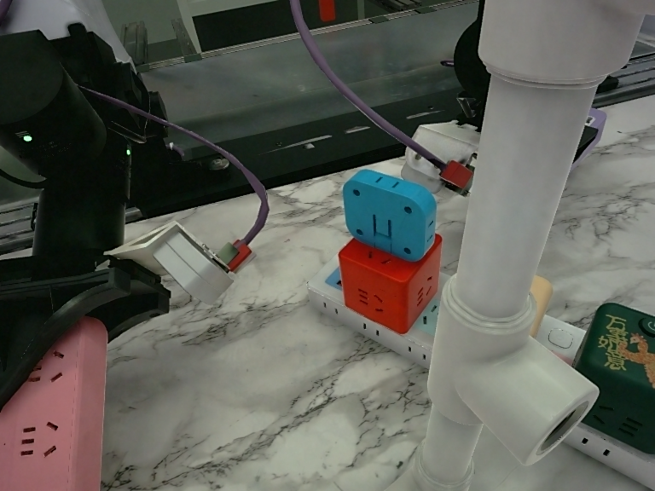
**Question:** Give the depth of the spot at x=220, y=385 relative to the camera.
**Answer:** It's about 35.6cm away.

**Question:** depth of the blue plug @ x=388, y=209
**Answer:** About 29.2cm.

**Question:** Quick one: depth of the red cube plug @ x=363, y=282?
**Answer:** Close to 32.6cm.

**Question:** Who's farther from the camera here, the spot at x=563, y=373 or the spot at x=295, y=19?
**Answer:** It would be the spot at x=295, y=19.

